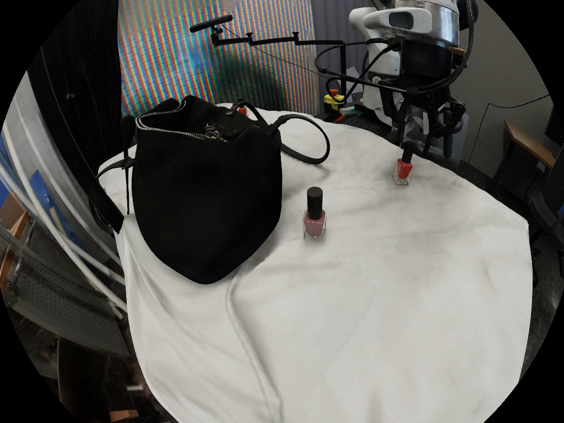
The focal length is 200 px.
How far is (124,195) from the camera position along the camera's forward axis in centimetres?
39.0

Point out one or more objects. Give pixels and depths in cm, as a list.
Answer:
- black bag (238, 175): 18.6 cm
- red nail polish (402, 171): 29.5 cm
- pink nail polish (311, 230): 23.5 cm

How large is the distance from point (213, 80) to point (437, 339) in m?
1.497

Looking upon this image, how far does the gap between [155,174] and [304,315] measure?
0.214m

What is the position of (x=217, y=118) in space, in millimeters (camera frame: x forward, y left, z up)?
(363, 131, 189)

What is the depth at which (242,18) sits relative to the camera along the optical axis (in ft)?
2.881

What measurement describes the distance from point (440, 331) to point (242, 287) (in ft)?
0.791

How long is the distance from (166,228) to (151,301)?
111mm

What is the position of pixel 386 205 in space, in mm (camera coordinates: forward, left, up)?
(288, -165, 10)

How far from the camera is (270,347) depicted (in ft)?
0.561

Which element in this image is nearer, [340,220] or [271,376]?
[271,376]

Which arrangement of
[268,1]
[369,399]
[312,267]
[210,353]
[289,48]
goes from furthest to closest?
[289,48], [268,1], [312,267], [210,353], [369,399]

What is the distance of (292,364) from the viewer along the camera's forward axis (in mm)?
157

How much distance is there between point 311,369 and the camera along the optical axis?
152 mm

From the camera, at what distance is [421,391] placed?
0.354 ft

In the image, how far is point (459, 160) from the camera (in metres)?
0.485

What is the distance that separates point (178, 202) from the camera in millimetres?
175

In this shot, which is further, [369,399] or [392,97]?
[392,97]
